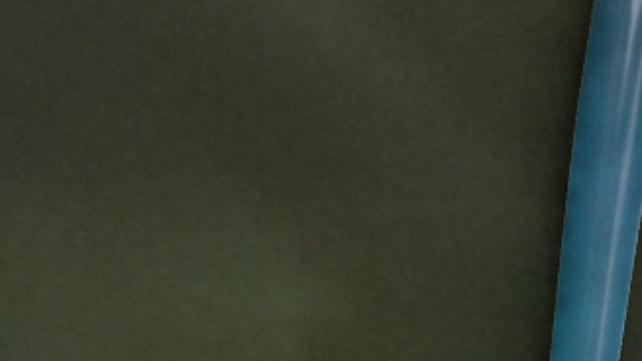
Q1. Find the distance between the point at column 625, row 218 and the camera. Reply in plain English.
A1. In this image, the depth of the point at column 625, row 218 is roughly 10.2 cm.

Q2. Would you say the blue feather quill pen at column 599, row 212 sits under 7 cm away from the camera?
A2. No.

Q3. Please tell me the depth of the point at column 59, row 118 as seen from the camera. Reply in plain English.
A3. The camera sees the point at column 59, row 118 at a depth of 10.1 cm.

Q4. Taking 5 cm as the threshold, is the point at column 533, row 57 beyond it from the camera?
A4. Yes.

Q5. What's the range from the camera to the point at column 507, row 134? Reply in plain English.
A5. From the viewpoint of this photo, the point at column 507, row 134 is 10.6 cm away.

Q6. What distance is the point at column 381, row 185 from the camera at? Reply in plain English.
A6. The estimated depth of the point at column 381, row 185 from the camera is 10.8 cm.

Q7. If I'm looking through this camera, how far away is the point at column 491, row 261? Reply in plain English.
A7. Seen from the camera, the point at column 491, row 261 lies at a depth of 11.4 cm.

